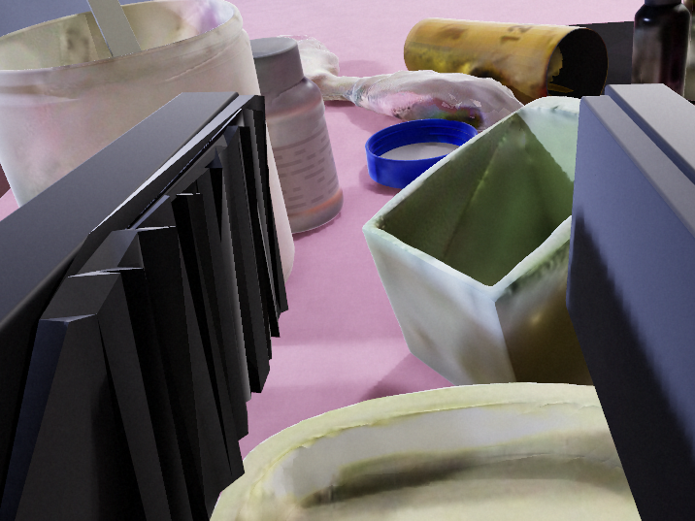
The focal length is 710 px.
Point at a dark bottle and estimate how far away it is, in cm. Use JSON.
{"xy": [657, 39], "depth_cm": 42.1}
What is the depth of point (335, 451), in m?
0.127
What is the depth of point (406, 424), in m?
0.128
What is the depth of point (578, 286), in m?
0.081
